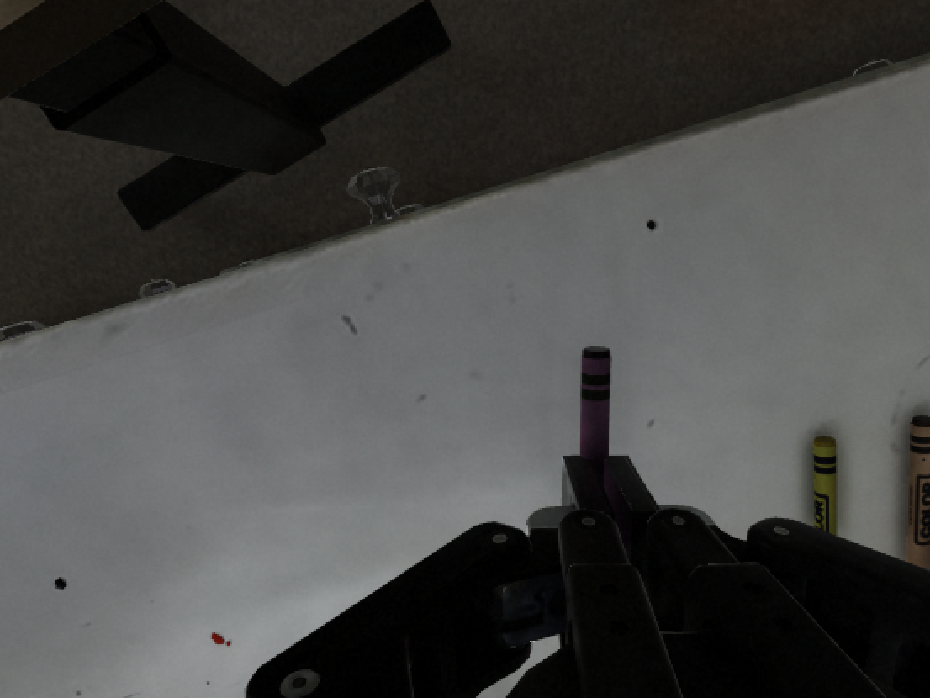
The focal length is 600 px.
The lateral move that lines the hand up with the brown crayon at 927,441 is 5.4 inches right.
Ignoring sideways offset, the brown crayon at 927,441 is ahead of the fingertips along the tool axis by 2.3 inches.
